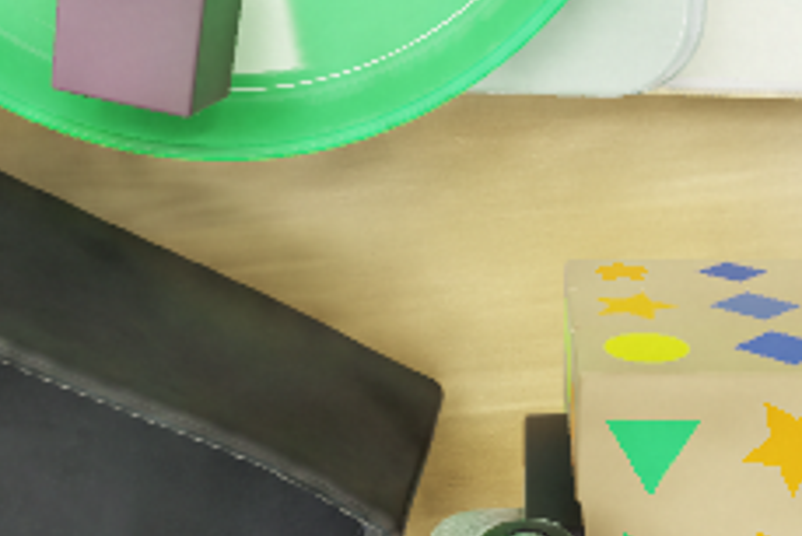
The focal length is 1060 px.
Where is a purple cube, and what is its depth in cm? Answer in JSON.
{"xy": [141, 54], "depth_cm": 18.6}
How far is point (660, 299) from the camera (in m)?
0.161
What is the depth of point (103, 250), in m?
0.235
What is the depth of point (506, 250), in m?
0.255
